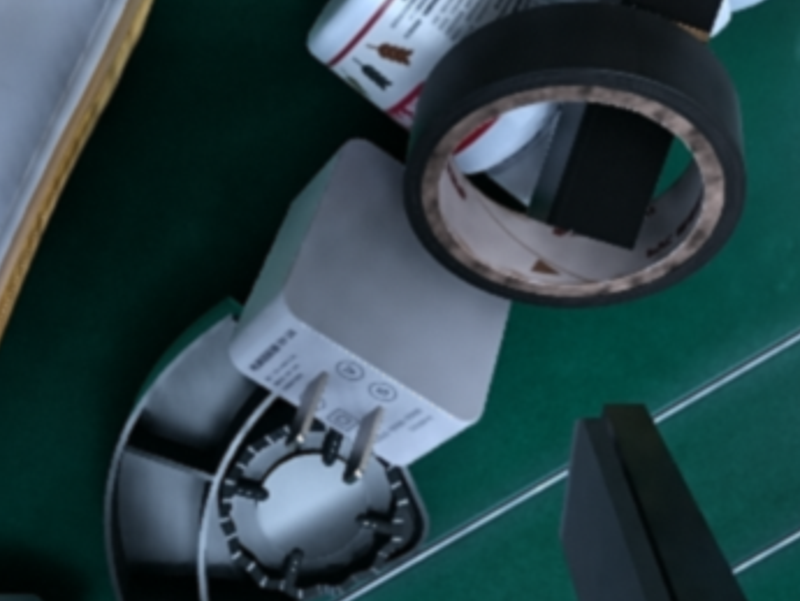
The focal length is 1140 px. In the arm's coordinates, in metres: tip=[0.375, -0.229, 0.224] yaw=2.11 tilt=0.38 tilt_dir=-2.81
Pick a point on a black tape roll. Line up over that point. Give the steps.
Black tape roll: at (703, 119)
Where the gripper would land: (176, 246)
Offset right in the image ≈ 0.086 m
Offset up in the image ≈ 0.031 m
Image right, in the arm's axes = (cos(yaw), sin(yaw)) = (cos(2.11), sin(2.11)) = (-0.513, 0.858)
Image up, in the arm's axes = (-sin(yaw), cos(yaw)) = (-0.858, -0.513)
Move = offset right × image right + offset up × image up = 0.086 × (-0.513, 0.858) + 0.031 × (-0.858, -0.513) = (-0.071, 0.058) m
Goal = tip + move = (0.375, -0.229) + (-0.071, 0.058) = (0.304, -0.171) m
Length of the move = √((-0.071)² + 0.058²) = 0.092 m
Lined up before moving (within 0.02 m)? 0.092 ≥ 0.02, so no
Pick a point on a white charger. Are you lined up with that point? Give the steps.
White charger: at (335, 305)
Where the gripper would land: (176, 246)
Offset right in the image ≈ 0.029 m
Offset up in the image ≈ -0.004 m
Image right, in the arm's axes = (cos(yaw), sin(yaw)) = (cos(2.11), sin(2.11)) = (-0.513, 0.858)
Image up, in the arm's axes = (-sin(yaw), cos(yaw)) = (-0.858, -0.513)
Move = offset right × image right + offset up × image up = 0.029 × (-0.513, 0.858) + (-0.004) × (-0.858, -0.513) = (-0.011, 0.027) m
Goal = tip + move = (0.375, -0.229) + (-0.011, 0.027) = (0.364, -0.202) m
Length of the move = √((-0.011)² + 0.027²) = 0.029 m
Lined up (within 0.02 m)? 0.029 ≥ 0.02, so no
